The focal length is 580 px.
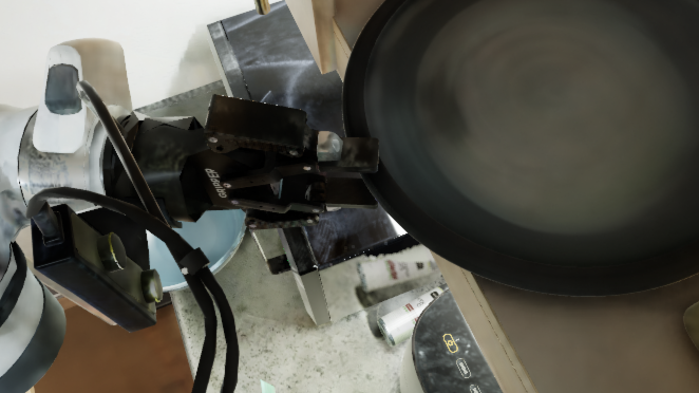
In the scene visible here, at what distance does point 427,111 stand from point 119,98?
0.215 meters

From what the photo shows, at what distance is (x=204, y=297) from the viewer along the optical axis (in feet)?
0.727

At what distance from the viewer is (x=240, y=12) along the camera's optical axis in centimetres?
101.5

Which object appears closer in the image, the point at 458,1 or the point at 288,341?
the point at 458,1

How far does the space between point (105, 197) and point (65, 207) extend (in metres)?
0.086

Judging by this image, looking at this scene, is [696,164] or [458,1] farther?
[458,1]

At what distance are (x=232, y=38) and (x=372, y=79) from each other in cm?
59.2

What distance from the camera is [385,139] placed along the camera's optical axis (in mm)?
395

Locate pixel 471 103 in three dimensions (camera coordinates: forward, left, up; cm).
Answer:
(40.6, -8.5, 6.5)

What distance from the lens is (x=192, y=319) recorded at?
40.20 inches

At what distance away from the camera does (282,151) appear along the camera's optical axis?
0.344 m

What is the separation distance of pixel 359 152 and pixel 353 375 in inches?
26.96

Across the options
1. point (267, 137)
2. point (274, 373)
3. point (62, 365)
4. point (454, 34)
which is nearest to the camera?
point (267, 137)

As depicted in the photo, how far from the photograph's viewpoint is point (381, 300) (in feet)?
3.246

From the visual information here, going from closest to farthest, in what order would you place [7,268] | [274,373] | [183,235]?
[7,268], [274,373], [183,235]

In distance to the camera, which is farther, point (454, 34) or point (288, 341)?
point (288, 341)

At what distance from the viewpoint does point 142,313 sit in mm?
381

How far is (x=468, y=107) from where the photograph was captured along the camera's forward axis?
40.4cm

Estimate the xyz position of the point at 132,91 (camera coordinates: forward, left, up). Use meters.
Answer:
(1.073, 0.405, 0.196)

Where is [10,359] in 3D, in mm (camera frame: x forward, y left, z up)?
(374, 223, -107)

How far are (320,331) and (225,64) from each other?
475mm

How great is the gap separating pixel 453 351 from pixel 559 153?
0.377m

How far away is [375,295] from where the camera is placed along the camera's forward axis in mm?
949
